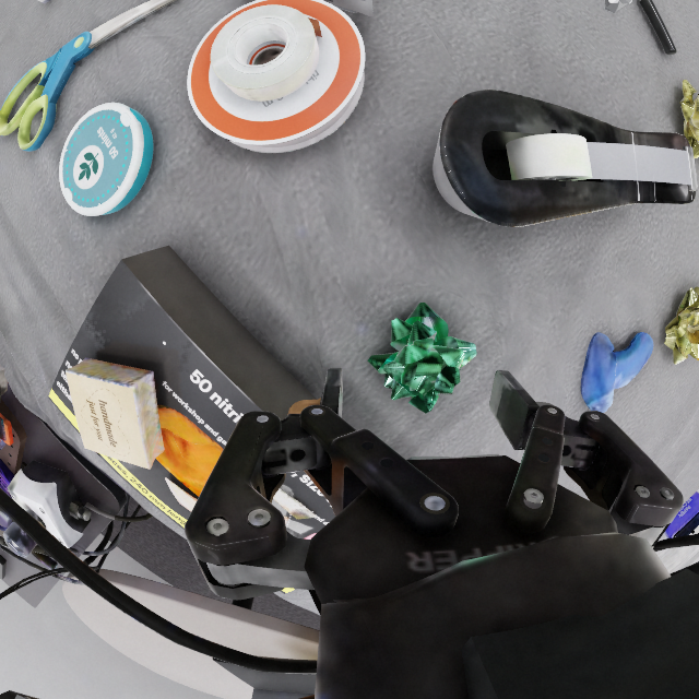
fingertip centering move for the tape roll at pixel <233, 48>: 9.2 cm left; 17.1 cm up
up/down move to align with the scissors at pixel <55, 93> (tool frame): 20.9 cm up
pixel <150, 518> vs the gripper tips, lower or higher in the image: lower
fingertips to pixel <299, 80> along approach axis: 1.6 cm
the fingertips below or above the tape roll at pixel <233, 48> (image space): below
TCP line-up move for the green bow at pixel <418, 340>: 0.3 cm right; 1.3 cm up
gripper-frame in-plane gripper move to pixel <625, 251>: 16.1 cm right; 7.5 cm up
